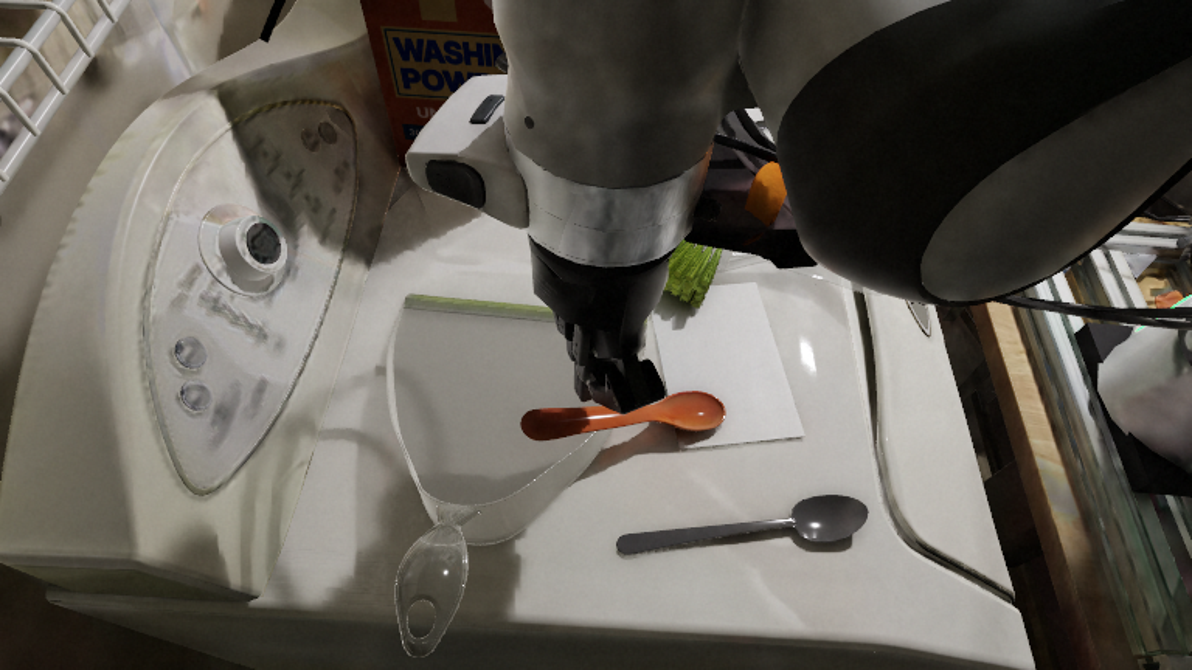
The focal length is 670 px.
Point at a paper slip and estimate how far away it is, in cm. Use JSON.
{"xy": [730, 371], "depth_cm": 54.2}
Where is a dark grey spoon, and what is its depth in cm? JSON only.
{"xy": [834, 520], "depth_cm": 47.5}
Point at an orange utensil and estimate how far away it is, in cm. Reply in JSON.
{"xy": [683, 416], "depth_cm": 51.2}
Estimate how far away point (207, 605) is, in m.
0.437
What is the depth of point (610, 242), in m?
0.275
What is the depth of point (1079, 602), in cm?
57.4
